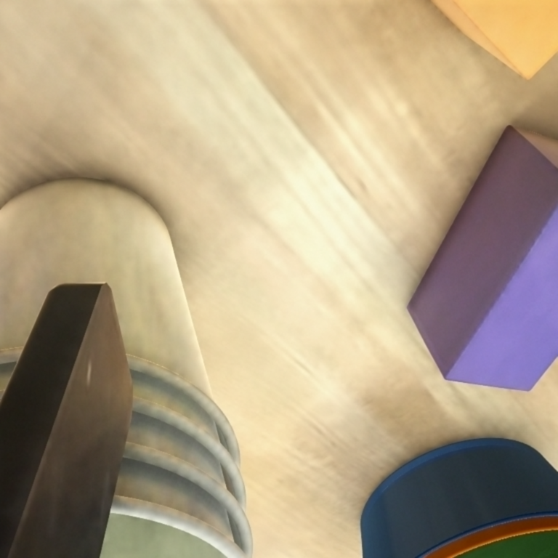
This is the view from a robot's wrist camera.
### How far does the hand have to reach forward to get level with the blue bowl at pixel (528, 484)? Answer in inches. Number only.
3.7

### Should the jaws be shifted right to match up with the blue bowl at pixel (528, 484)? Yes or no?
yes

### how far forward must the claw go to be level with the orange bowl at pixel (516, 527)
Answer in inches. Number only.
2.8

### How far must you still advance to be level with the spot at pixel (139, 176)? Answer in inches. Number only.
4.2

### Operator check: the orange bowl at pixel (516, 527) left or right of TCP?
right

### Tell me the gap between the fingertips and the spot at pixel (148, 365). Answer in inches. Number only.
2.0

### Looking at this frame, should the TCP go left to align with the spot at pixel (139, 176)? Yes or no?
yes

